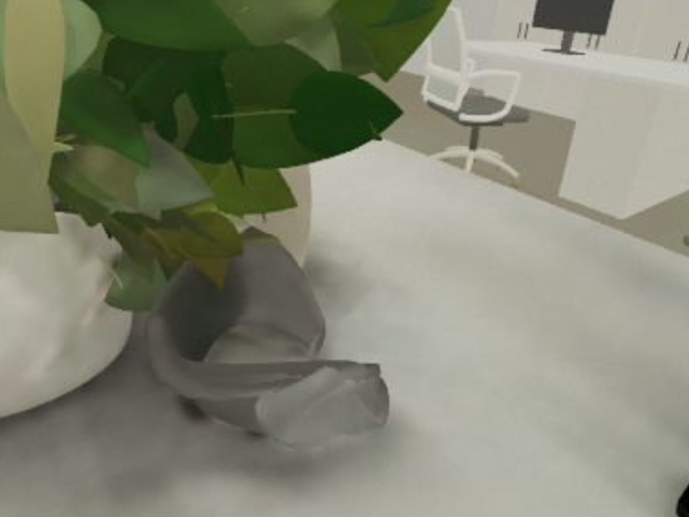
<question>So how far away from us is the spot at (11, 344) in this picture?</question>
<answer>around 0.279 m</answer>
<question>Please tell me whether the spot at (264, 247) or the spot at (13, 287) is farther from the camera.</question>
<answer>the spot at (264, 247)</answer>
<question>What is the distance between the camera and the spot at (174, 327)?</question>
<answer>around 0.308 m</answer>
